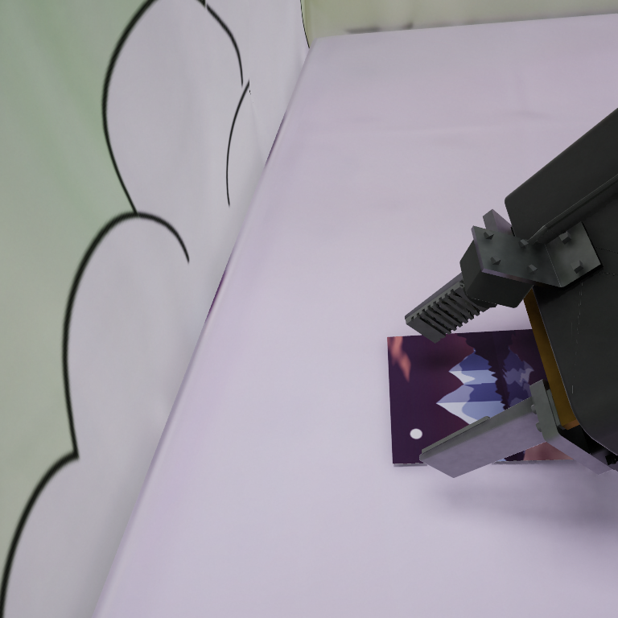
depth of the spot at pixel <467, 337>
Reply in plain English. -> The camera depth at the spot at pixel <467, 337> is 0.379 m.
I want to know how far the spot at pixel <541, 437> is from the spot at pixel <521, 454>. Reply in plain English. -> As the crow flies, the spot at pixel <541, 437> to the spot at pixel <521, 454> is 0.069 m.
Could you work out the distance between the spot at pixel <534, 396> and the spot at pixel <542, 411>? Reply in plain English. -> The direct distance between the spot at pixel <534, 396> and the spot at pixel <542, 411> works out to 0.008 m.
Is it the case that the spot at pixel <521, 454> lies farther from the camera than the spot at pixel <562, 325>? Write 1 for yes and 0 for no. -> 1
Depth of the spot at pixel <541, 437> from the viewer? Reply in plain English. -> The estimated depth of the spot at pixel <541, 437> from the camera is 0.256 m.
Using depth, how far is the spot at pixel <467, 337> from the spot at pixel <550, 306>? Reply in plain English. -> From the spot at pixel <467, 337> to the spot at pixel <550, 306> it is 0.131 m.
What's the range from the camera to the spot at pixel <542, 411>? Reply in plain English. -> From where the picture was taken, the spot at pixel <542, 411> is about 0.230 m away.
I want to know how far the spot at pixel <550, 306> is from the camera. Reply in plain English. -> Looking through the camera, the spot at pixel <550, 306> is about 0.249 m away.
